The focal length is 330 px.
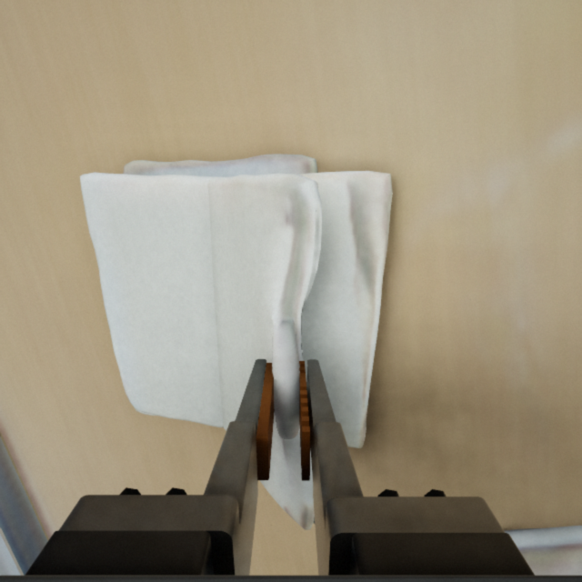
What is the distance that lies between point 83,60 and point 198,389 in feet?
0.659

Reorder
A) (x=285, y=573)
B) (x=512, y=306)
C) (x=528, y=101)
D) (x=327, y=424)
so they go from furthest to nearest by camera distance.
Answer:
(x=285, y=573) > (x=512, y=306) > (x=528, y=101) > (x=327, y=424)

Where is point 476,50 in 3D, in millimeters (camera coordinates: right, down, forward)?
(73, -94, 130)

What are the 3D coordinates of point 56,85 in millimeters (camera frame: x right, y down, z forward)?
(-143, -125, 202)

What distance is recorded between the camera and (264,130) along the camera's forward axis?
167 millimetres

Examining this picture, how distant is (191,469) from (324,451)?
23.2cm

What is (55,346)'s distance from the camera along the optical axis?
0.276 m

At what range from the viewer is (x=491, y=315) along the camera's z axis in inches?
6.11

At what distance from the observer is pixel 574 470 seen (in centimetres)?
16.2

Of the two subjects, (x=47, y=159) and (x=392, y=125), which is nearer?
(x=392, y=125)

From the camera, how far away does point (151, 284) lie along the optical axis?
18.2cm

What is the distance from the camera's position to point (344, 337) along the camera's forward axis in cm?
16.8

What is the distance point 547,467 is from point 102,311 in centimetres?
28.9

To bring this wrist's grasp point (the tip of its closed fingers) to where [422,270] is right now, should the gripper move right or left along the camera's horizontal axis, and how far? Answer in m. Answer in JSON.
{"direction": "right", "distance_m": 0.065}

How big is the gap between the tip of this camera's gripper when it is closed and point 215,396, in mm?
85

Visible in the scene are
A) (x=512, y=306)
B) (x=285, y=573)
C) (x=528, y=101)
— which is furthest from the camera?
(x=285, y=573)

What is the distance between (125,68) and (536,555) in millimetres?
343

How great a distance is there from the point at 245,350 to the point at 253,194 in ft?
0.225

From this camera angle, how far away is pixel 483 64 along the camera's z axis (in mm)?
130

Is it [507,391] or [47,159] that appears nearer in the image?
[507,391]

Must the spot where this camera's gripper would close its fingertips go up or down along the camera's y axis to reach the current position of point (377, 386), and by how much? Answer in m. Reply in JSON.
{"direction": "down", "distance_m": 0.021}

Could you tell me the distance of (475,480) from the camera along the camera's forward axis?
0.182m

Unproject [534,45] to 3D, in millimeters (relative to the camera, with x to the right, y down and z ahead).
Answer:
(91, -92, 124)

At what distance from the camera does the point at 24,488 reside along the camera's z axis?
369 millimetres

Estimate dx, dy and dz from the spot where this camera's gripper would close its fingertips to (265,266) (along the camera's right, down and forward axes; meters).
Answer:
(-0.008, -0.041, 0.001)

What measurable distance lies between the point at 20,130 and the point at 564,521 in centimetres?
39.7
